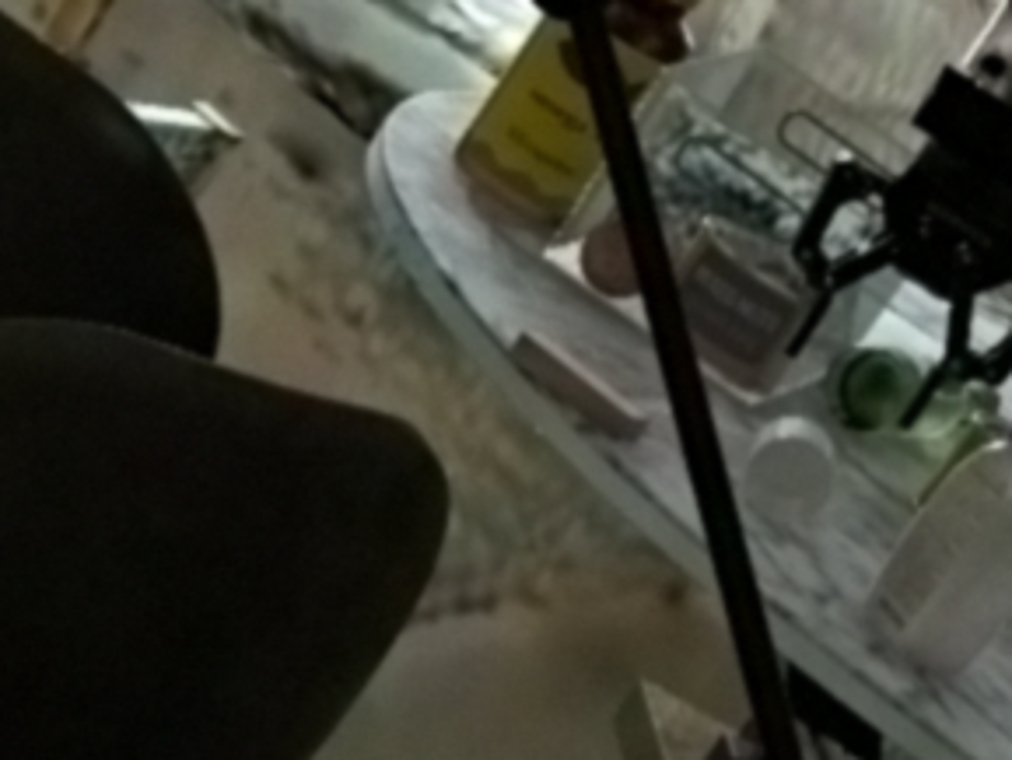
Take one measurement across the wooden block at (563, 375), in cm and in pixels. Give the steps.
Physical span ≈ 8.0 cm
Opposite edges: (518, 340), (640, 436)
Span in the image = √((640 − 518)² + (436 − 340)²) = 155 px
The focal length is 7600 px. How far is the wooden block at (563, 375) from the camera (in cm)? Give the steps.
Depth = focal length × physical span ÷ span in the image = 7600 × 8.0 ÷ 155 = 392.3 cm
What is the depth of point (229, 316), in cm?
544.7
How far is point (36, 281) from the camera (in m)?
3.681
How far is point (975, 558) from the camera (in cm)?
383.4
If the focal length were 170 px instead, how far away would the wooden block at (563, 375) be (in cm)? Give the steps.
Depth = focal length × physical span ÷ span in the image = 170 × 8.0 ÷ 155 = 8.8 cm
